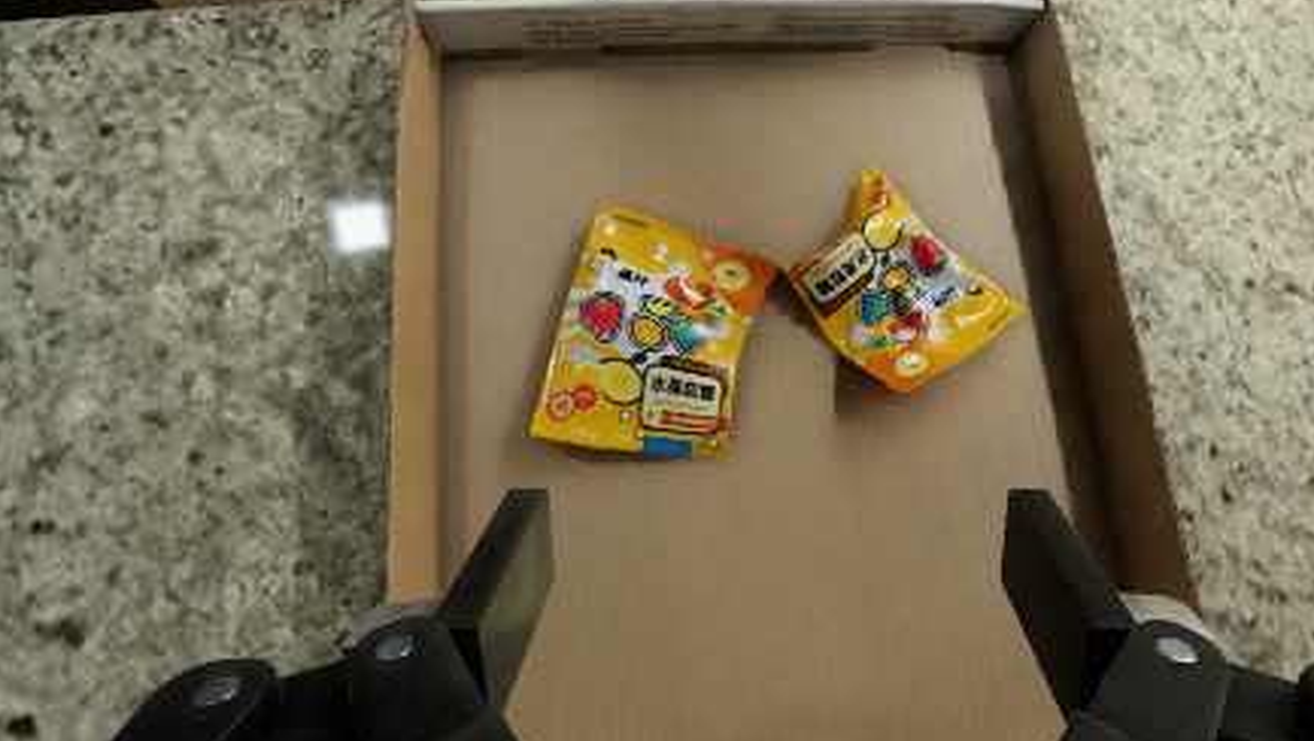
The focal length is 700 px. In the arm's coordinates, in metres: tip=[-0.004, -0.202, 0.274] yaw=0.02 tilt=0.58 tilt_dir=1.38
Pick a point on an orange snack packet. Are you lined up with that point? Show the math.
Orange snack packet: pixel (647, 378)
Where the gripper would land: (718, 492)
Offset right in the picture ≈ -0.034 m
Offset up in the picture ≈ 0.050 m
Picture right, in the arm's axes = (cos(yaw), sin(yaw)) = (cos(0.02), sin(0.02)) = (1.000, 0.020)
Picture up, in the arm's axes = (-sin(yaw), cos(yaw)) = (-0.020, 1.000)
Move = offset right · picture right + offset up · picture up = -0.034 · (1.000, 0.020) + 0.050 · (-0.020, 1.000) = (-0.035, 0.049) m
Target = tip + move = (-0.004, -0.202) + (-0.035, 0.049) = (-0.039, -0.153) m
Distance to move = √((-0.035)² + 0.049²) = 0.060 m
Lined up (within 0.02 m)? 0.060 ≥ 0.02, so no
